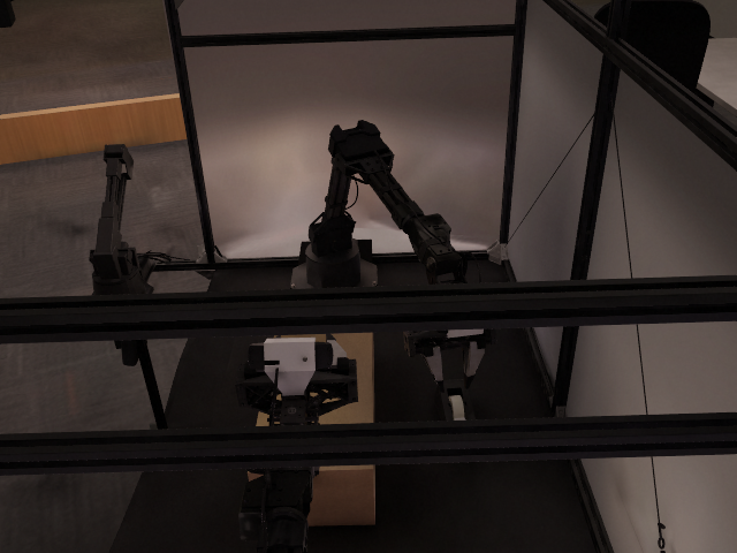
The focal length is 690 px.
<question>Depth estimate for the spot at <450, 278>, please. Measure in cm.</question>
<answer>168.2 centimeters</answer>
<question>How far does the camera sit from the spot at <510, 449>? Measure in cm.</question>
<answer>45.7 centimeters</answer>
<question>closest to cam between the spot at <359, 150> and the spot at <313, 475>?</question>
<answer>the spot at <313, 475></answer>
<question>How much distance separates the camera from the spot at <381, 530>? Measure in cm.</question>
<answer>106.8 centimeters</answer>
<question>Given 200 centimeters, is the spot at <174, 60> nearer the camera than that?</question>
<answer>yes</answer>
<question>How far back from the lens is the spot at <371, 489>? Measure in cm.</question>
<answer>103.2 centimeters</answer>
